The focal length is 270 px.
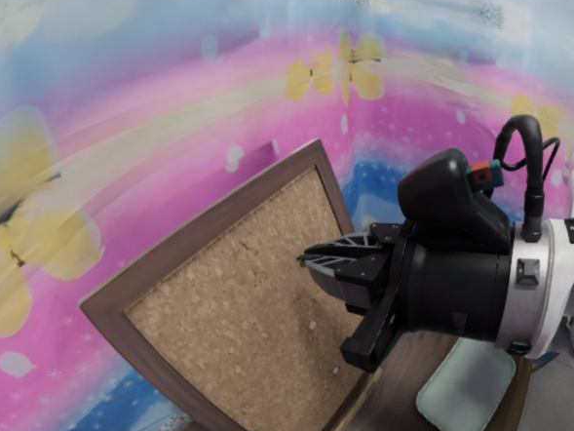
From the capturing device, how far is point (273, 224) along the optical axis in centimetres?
26.9

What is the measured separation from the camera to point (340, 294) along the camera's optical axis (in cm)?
18.4

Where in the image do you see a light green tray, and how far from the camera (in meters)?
[472, 381], 0.395 meters

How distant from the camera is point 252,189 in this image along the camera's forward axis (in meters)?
0.247

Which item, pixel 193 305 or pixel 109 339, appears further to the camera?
pixel 193 305

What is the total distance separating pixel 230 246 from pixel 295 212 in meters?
0.088

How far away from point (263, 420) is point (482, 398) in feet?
1.544

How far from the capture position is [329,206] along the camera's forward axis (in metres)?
0.331

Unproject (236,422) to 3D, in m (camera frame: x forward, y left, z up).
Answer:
(0.223, 0.052, -0.222)

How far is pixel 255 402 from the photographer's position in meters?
0.244

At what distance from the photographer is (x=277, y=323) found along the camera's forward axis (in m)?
0.269

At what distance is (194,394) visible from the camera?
19.6cm

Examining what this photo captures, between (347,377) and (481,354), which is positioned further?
(481,354)

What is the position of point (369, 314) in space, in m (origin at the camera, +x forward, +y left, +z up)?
(0.146, -0.049, -0.058)

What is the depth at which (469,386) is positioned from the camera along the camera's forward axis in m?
0.388

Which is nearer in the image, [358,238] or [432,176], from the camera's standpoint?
[432,176]

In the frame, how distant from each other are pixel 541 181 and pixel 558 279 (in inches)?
1.75

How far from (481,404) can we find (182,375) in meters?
0.574
